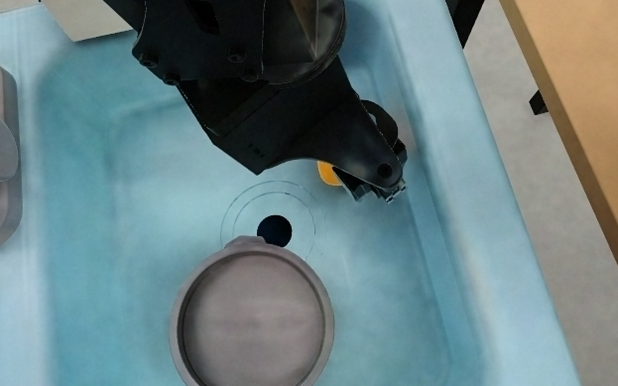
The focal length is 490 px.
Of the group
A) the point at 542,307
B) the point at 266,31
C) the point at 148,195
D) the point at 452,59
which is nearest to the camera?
the point at 266,31

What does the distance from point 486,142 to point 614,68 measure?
0.221m

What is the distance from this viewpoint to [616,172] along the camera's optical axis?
338 mm

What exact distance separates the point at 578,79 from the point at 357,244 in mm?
228

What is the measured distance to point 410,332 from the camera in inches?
9.53

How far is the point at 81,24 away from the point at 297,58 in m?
0.136

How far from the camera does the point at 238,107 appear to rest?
147 millimetres

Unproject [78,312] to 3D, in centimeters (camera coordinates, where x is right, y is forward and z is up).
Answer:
(-10.3, 22.1, -5.3)

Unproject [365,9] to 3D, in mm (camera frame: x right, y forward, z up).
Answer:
(28, 242, 90)

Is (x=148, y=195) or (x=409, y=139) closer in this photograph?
(x=409, y=139)

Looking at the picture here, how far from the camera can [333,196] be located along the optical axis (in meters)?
0.265

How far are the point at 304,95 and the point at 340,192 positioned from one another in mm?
108

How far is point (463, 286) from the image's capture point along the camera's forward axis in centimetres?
19.8

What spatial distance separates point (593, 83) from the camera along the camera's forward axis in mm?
357

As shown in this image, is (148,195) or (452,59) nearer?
(452,59)

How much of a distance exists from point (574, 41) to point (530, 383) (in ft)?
0.939

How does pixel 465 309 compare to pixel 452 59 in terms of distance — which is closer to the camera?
pixel 465 309

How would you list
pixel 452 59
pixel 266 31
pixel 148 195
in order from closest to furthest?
pixel 266 31, pixel 452 59, pixel 148 195

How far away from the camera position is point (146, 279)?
0.257 meters

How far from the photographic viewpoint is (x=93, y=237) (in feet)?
0.807

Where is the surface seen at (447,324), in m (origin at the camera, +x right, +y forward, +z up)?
(0.065, 0.230, -0.062)

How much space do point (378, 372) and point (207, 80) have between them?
6.39 inches

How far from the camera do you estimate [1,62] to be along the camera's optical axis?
236 millimetres
